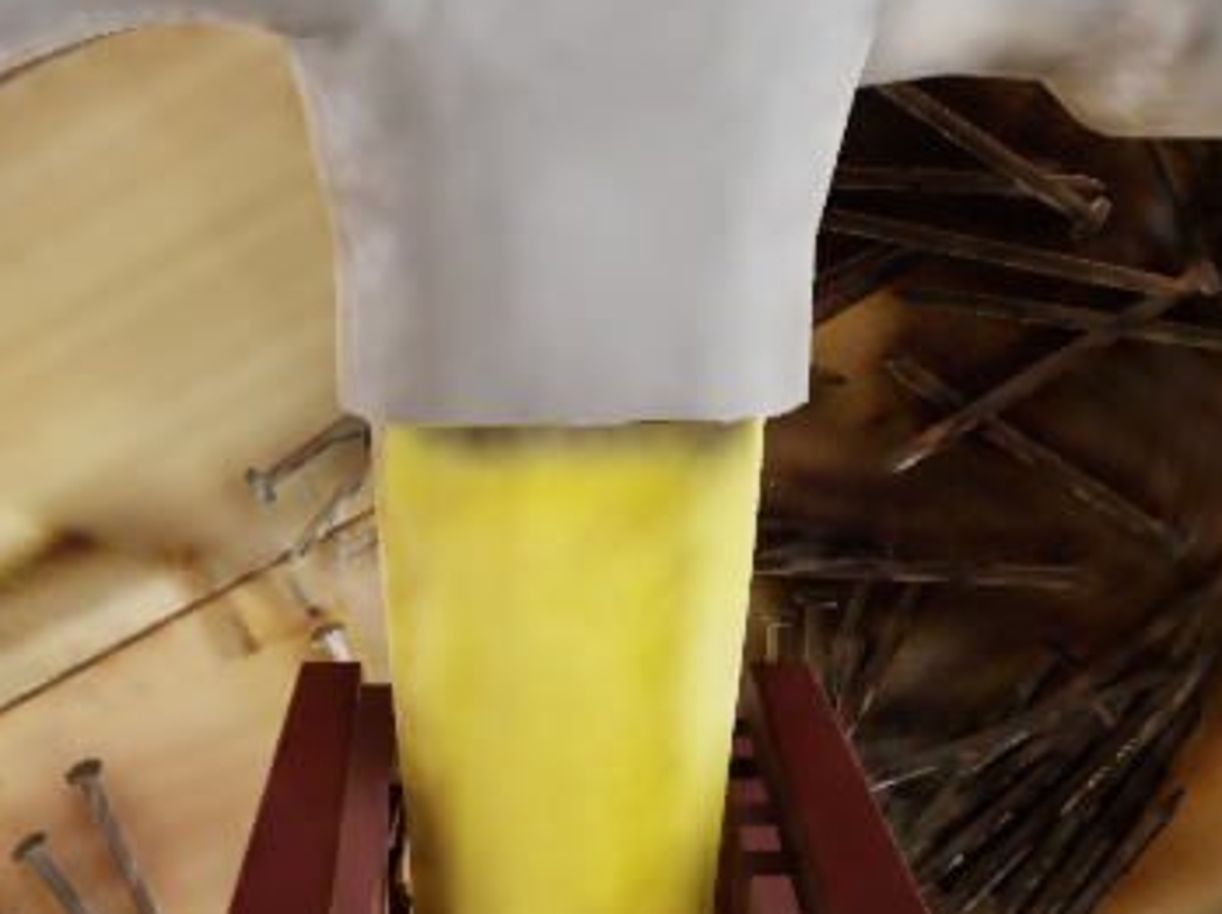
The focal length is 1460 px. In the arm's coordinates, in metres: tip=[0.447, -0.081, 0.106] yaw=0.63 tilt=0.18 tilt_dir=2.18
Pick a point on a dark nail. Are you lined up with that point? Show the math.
Dark nail: pixel (33, 852)
Where the gripper would land: (508, 417)
Gap right in the picture ≈ -0.067 m
Gap up in the picture ≈ -0.064 m
Picture right, in the arm's axes = (cos(yaw), sin(yaw)) = (cos(0.63), sin(0.63)) = (0.808, 0.589)
Picture up, in the arm's axes = (-sin(yaw), cos(yaw)) = (-0.589, 0.808)
Move = gap right × picture right + gap up × picture up = -0.067 × (0.808, 0.589) + (-0.064) × (-0.589, 0.808) = (-0.016, -0.091) m
Target = tip + move = (0.447, -0.081) + (-0.016, -0.091) = (0.431, -0.172) m
Length of the move = √((-0.016)² + (-0.091)²) = 0.092 m
Lined up (within 0.02 m)? 0.092 ≥ 0.02, so no
